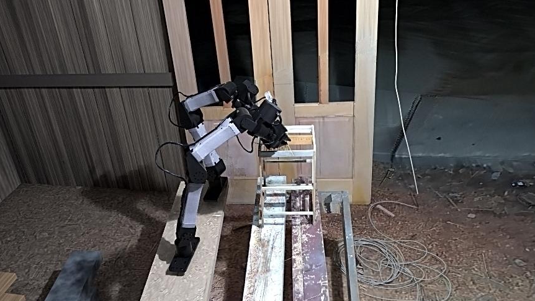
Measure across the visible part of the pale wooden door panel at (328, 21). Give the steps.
True size: about 56.5 cm
Endpoints: (269, 21), (377, 21)
Apparent size = 377 - 269 = 108 px
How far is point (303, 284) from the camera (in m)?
1.793
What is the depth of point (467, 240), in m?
2.777
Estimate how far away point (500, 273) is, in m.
2.537
